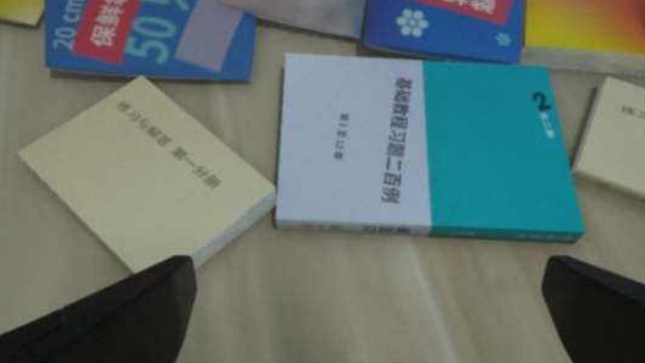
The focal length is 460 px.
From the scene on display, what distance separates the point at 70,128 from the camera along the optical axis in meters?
0.436

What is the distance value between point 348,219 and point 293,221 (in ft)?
0.151

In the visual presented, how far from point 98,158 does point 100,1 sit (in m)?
0.212

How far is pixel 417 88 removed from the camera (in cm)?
46.0

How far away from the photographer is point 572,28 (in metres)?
0.504

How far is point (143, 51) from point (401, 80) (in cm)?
26.5

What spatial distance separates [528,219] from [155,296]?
1.152ft

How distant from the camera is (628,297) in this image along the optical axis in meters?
0.080

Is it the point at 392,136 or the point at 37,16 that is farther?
the point at 37,16

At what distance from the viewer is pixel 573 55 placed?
0.492 metres

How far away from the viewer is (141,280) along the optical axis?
9.1 centimetres

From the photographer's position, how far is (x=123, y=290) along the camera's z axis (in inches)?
3.38

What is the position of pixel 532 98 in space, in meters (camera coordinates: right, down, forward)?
(0.203, -0.076, 0.451)

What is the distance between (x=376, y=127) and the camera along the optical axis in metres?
0.433

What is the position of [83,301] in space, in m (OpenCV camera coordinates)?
(-0.043, 0.022, 0.081)

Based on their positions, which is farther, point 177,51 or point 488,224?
point 177,51

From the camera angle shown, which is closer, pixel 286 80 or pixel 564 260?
pixel 564 260
